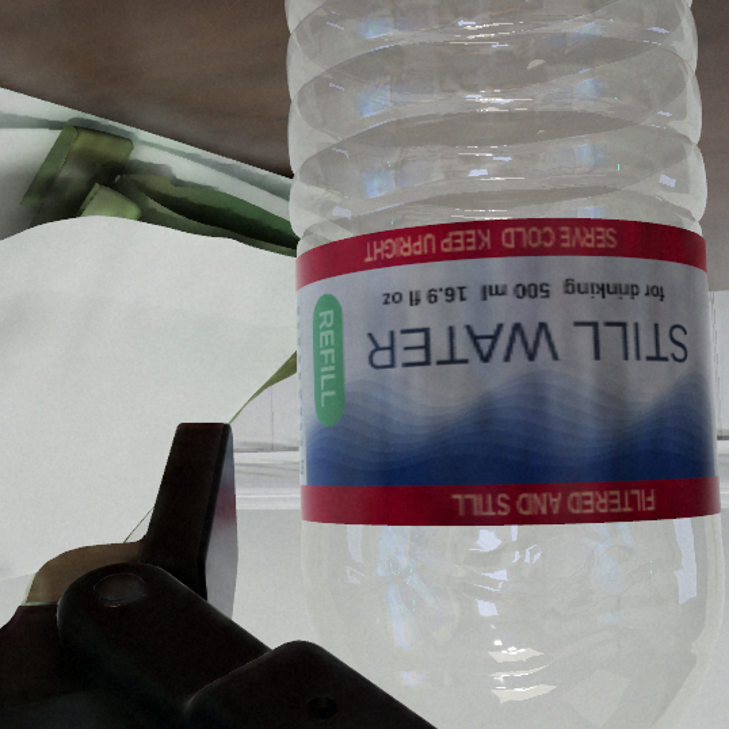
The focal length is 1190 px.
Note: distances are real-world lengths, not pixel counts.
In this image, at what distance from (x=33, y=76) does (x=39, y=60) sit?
1.7cm

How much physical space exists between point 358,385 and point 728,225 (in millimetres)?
572

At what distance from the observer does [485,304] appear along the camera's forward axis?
0.157 m

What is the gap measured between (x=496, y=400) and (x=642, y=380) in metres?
0.020

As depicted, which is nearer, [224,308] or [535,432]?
[535,432]

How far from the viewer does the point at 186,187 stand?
476mm

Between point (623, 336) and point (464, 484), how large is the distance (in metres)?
0.029

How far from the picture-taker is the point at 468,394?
0.156 metres

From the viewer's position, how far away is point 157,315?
492 millimetres

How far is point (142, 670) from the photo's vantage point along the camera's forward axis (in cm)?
10.1

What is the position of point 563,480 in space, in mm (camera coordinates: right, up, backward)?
(25, -15, -155)

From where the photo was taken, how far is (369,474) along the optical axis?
6.39 inches

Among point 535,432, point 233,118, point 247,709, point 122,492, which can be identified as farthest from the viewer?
point 122,492

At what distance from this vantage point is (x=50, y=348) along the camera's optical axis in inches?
18.41

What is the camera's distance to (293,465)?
3.664 feet

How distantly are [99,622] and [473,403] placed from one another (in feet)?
0.212

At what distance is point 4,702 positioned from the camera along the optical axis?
106 millimetres

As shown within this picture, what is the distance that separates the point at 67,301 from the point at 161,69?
0.113m

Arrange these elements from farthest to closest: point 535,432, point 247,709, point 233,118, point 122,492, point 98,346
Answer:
point 122,492, point 98,346, point 233,118, point 535,432, point 247,709

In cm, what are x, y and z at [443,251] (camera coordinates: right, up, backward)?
(1.0, 1.5, -15.8)

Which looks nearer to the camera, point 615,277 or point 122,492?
point 615,277

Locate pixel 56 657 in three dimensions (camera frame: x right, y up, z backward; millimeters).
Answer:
(-29, -28, -112)

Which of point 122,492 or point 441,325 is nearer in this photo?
point 441,325
